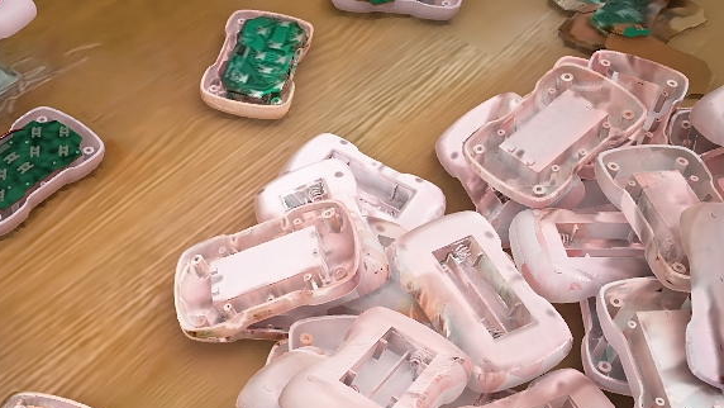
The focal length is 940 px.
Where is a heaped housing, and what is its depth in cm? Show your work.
Pixel: (444, 275)
Edge pixels: (424, 223), (533, 378)
Apparent span = √((533 − 424)² + (378 − 223)²) = 189 px
Real span ≈ 8.7 cm
Distance = focal length × real span ÷ apparent span = 940 × 8.7 ÷ 189 = 43.3 cm
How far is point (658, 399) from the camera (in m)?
0.388
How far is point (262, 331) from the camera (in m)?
0.438
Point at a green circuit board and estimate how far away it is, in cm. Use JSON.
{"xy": [9, 172], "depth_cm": 49.6}
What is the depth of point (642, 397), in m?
0.403
